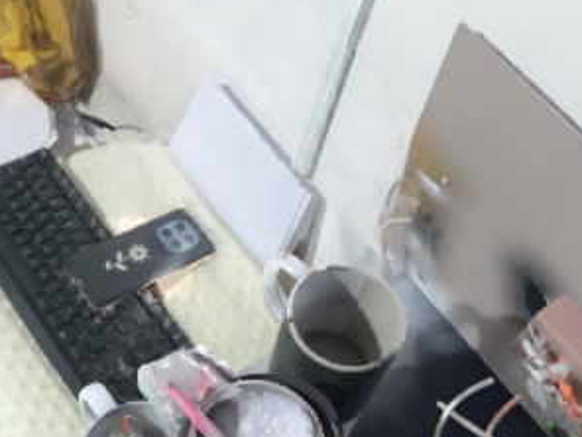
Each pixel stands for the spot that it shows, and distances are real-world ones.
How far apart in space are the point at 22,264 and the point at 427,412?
19.84 inches

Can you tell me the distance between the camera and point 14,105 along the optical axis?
1172 millimetres

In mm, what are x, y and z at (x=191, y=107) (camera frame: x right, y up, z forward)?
(-122, 136, 1012)

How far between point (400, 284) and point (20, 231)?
46.8 centimetres

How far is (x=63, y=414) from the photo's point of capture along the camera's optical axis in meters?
0.864

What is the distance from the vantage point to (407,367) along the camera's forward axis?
2.449 ft

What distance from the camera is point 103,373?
888mm

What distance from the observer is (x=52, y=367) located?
0.895 metres

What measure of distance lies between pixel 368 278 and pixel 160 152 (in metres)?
0.581

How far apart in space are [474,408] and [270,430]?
31.0 cm

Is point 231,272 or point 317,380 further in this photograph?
point 231,272

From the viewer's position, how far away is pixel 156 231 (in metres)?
0.998

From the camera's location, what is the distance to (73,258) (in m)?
0.947

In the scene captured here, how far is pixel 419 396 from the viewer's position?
0.730 m

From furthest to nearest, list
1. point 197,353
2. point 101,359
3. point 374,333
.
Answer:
1. point 101,359
2. point 374,333
3. point 197,353

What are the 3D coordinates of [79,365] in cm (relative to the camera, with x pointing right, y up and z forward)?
(-23.1, -16.1, 89.3)

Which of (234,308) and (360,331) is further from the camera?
(234,308)
